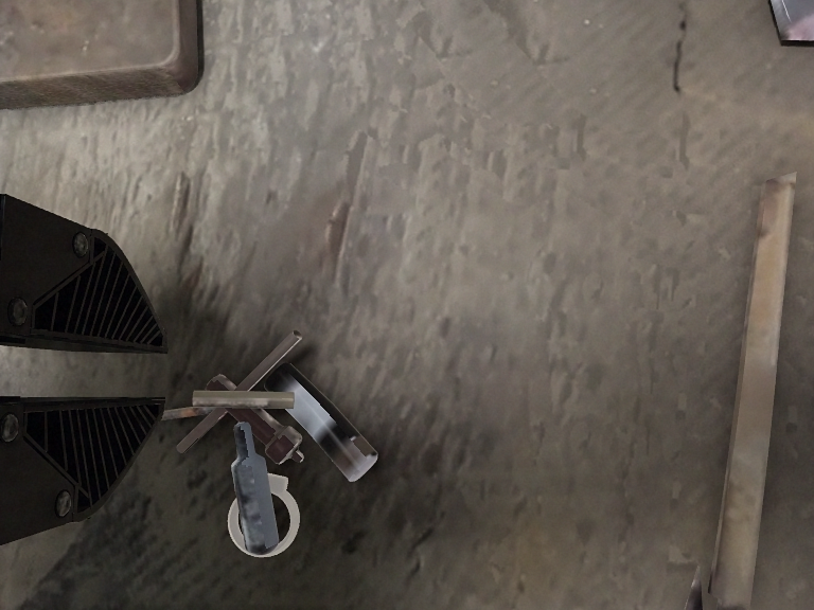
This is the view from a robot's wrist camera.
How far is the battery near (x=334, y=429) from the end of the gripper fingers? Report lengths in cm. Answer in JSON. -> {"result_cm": 6.0}
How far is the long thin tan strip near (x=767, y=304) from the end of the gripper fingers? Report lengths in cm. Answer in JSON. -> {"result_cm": 18.4}
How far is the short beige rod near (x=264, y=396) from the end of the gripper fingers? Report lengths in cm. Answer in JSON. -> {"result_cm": 4.0}
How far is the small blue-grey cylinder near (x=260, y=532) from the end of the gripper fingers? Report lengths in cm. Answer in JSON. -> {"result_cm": 5.6}
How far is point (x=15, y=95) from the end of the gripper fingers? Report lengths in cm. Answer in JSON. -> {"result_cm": 11.5}
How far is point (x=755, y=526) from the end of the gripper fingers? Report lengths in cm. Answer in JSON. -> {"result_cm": 17.9}
